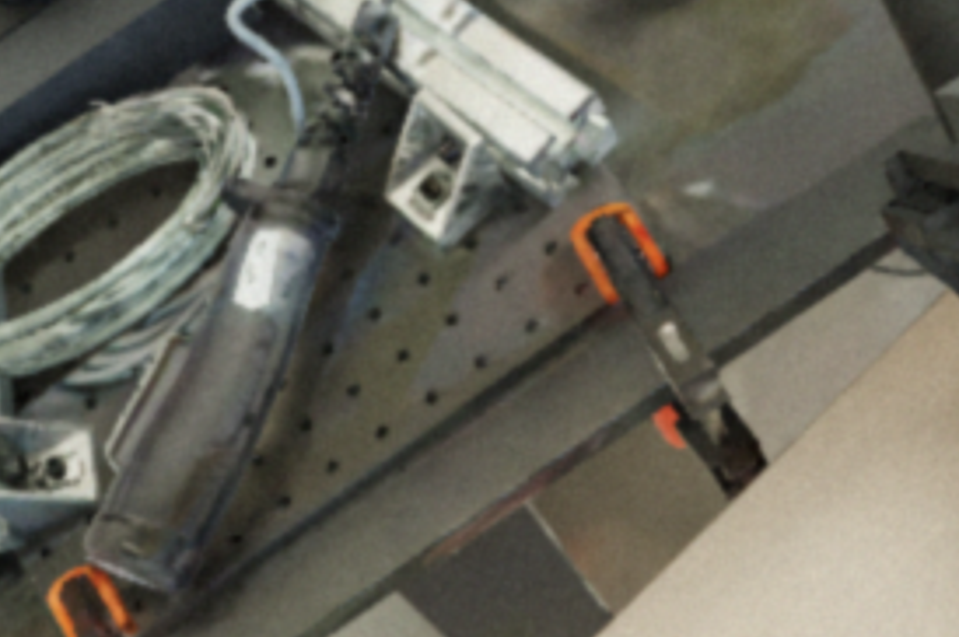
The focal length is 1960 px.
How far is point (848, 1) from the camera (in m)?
0.823
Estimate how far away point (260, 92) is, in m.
0.905
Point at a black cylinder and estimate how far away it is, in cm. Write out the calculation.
Location: (152, 449)
Edge pixels: (123, 577), (379, 4)
Size in pixels = sqrt((379 - 123)^2 + (577 - 4)^2) = 628 px
Physical size: about 26.3 cm
Distance from the camera = focal length * physical size / size in pixels = 1960 * 26.3 / 628 = 82.1 cm
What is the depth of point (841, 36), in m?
0.819
